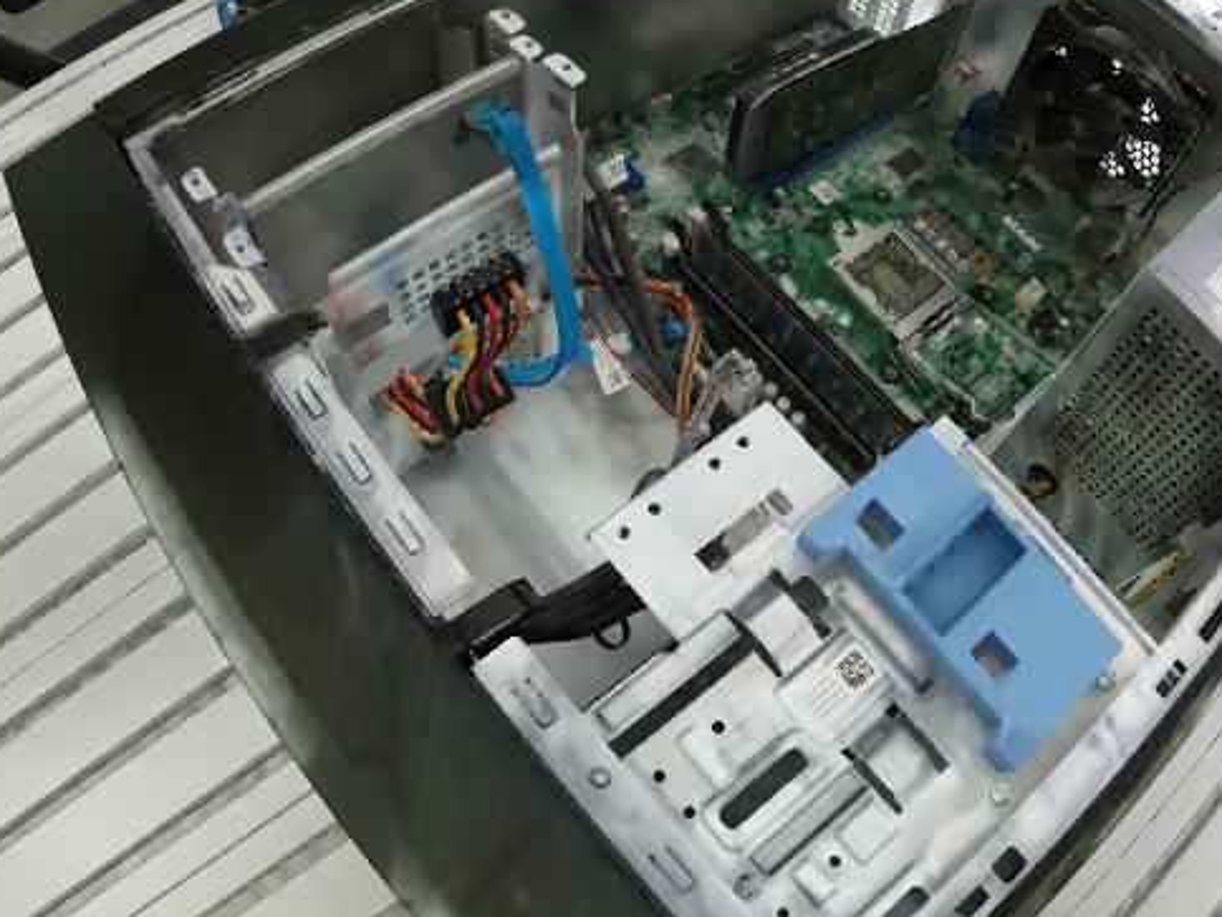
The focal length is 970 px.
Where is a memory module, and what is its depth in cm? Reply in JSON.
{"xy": [859, 405], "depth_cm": 39.8}
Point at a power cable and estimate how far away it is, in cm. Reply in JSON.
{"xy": [480, 385], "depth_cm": 26.1}
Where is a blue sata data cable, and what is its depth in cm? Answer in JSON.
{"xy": [498, 127], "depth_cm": 24.1}
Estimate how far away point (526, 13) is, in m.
0.384
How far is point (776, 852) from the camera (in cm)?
20.9
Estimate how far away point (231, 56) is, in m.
0.285
